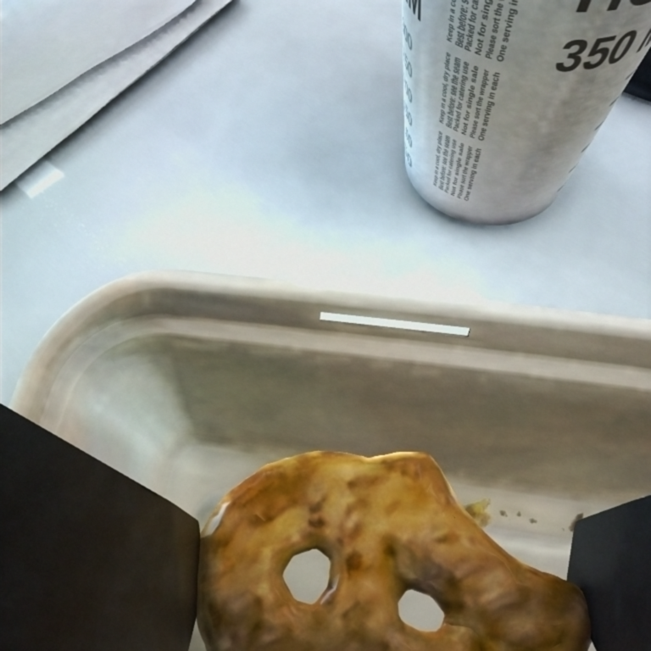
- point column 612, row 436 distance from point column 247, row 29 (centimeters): 23.4
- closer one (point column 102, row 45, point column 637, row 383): point column 637, row 383
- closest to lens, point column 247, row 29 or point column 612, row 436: point column 612, row 436
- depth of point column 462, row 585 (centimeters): 9.6
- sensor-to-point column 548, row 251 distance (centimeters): 24.1
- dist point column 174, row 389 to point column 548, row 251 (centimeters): 14.1
